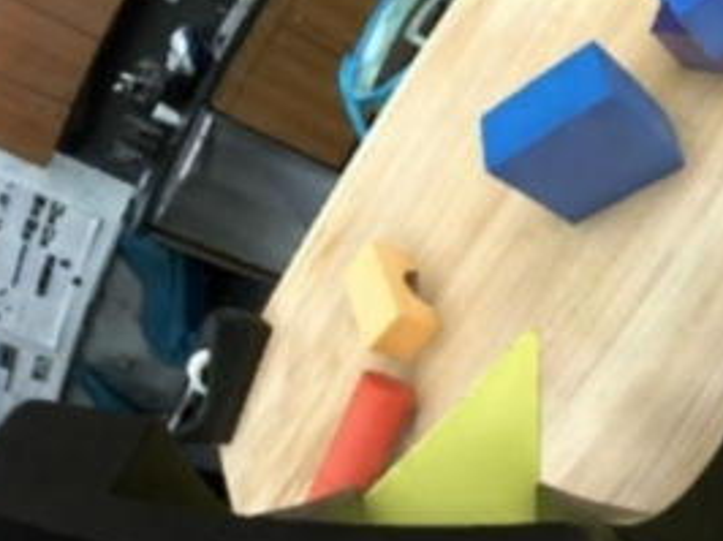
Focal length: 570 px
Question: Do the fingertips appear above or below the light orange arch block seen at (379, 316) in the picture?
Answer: below

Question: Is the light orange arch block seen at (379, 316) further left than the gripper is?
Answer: yep

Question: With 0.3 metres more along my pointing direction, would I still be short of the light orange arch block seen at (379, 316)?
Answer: nope

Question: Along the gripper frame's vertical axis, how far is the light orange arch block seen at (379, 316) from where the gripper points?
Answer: down by 0.071 metres

